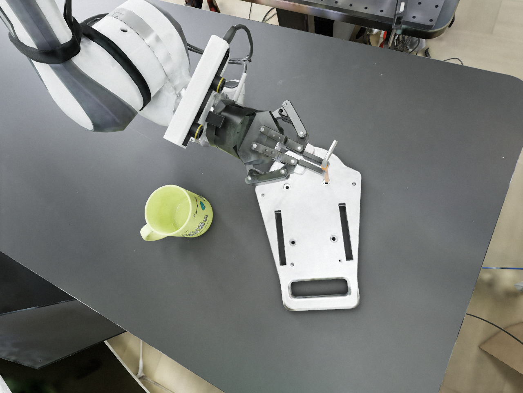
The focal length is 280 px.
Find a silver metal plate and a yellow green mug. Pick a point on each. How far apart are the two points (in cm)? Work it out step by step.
Silver metal plate: pixel (314, 208), depth ≈ 48.2 cm
Yellow green mug: pixel (194, 213), depth ≈ 46.2 cm
Gap across the image ≈ 20.5 cm
Depth gap = 48.2 − 46.2 = 2.0 cm
Straight-line distance = √(gap across the image² + depth gap²) = √(20.5² + 2.0²) = 20.6 cm
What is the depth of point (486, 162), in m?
0.456
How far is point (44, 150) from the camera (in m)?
0.661
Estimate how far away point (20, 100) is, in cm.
70.7
